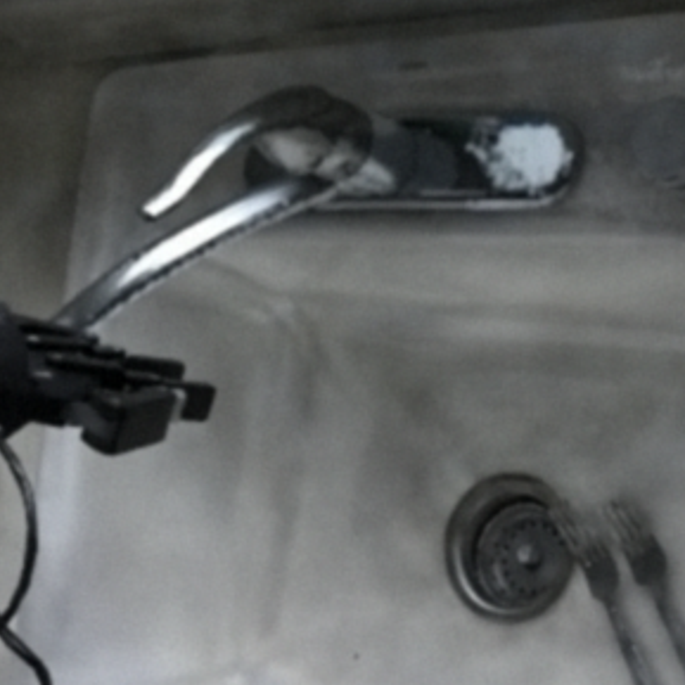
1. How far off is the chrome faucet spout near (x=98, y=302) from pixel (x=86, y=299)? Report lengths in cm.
0.9
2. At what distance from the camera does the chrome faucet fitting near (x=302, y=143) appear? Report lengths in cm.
73.6
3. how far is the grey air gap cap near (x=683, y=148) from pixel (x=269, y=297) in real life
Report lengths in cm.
49.5
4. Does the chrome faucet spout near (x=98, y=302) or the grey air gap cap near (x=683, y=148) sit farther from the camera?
chrome faucet spout
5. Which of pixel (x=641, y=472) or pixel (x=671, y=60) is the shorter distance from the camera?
pixel (x=671, y=60)
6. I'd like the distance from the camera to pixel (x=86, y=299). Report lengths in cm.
79.1
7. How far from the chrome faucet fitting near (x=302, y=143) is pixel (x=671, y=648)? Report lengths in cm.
42.1
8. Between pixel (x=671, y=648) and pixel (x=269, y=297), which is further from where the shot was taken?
pixel (x=269, y=297)
